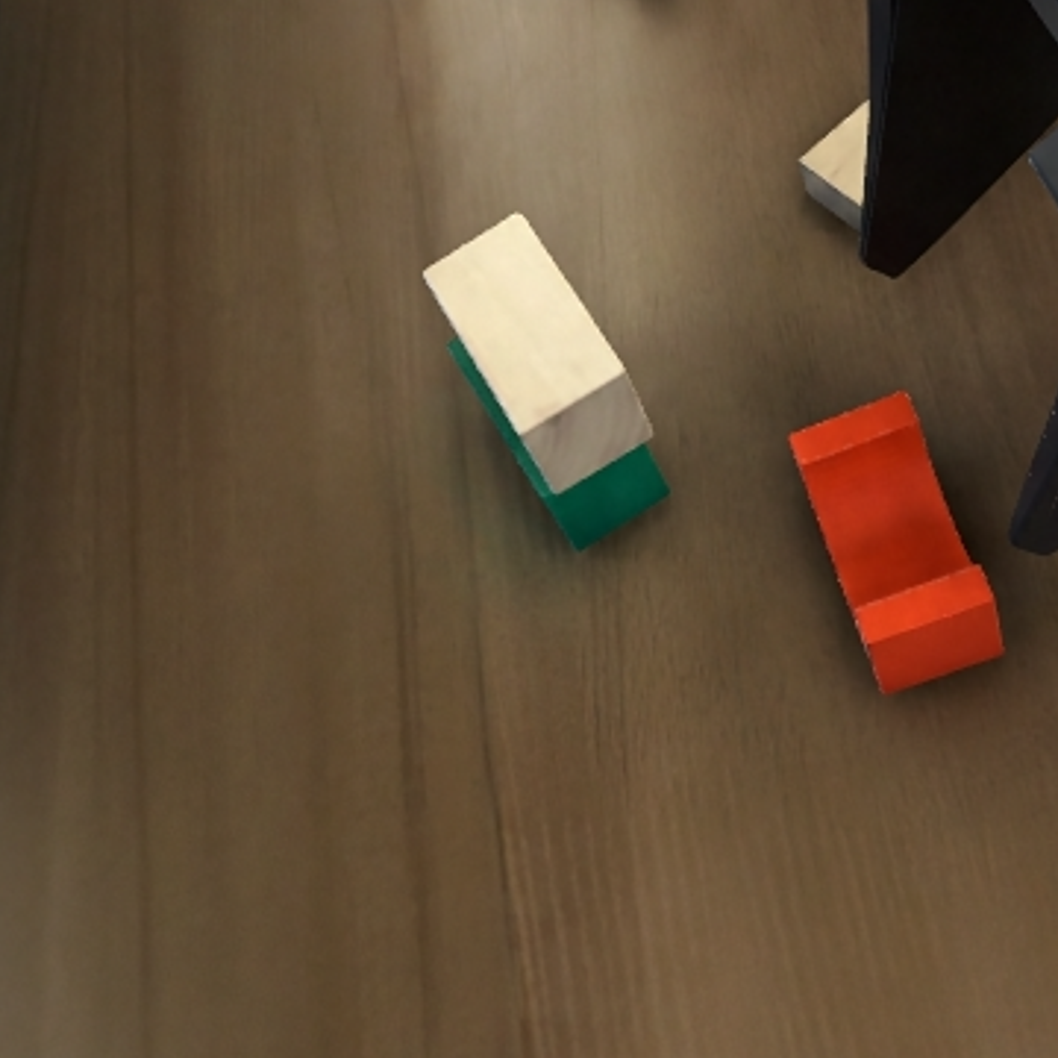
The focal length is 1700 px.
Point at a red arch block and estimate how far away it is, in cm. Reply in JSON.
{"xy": [900, 615], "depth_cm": 37.7}
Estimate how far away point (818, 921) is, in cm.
38.3
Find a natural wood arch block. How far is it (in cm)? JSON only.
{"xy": [595, 418], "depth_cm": 40.3}
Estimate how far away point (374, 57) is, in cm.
56.0
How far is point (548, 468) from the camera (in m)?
0.411
